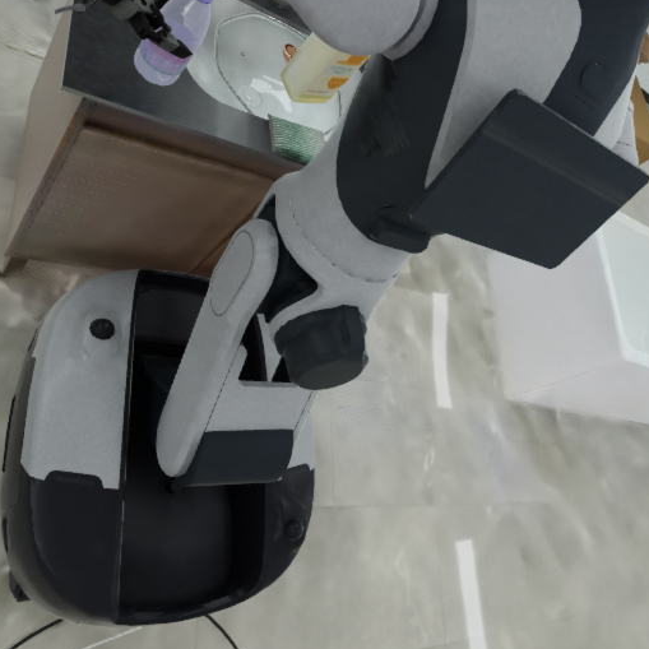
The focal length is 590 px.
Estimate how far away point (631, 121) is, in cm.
89.3
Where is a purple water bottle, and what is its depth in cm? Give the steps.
Pixel: (194, 12)
Edge pixels: (173, 36), (202, 2)
Size in the image = √((202 − 173)² + (36 − 2)²) = 45 px
Physical size ≈ 6.8 cm
Depth = focal length × physical size ÷ size in the image = 590 × 6.8 ÷ 45 = 89.2 cm
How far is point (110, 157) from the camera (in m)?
1.070
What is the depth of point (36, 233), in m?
1.271
